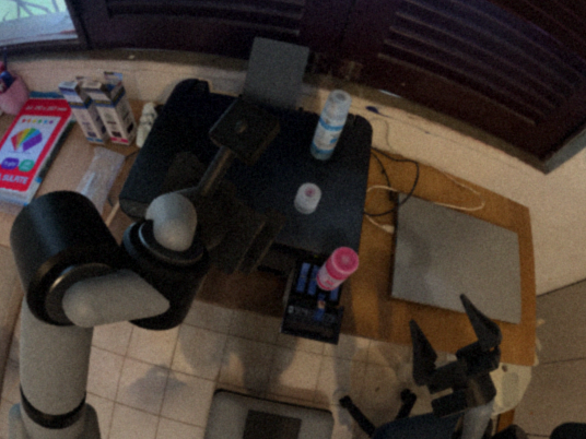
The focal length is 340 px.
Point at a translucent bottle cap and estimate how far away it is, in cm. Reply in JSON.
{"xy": [307, 201], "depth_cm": 47.3}
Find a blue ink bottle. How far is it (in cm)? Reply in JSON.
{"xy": [324, 143], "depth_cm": 49.2}
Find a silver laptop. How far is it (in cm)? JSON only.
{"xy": [464, 247], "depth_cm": 70.4}
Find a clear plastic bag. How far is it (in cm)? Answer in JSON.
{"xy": [108, 169], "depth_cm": 67.7}
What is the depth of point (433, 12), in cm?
43.6
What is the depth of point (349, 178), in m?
0.532
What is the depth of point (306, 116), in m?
0.562
